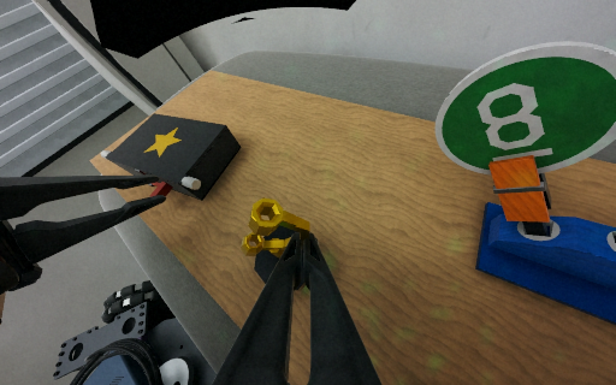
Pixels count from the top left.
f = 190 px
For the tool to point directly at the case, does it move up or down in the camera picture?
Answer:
up
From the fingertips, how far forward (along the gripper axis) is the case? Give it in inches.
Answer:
roughly 4.5 in
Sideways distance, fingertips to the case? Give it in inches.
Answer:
left: 4.7 in
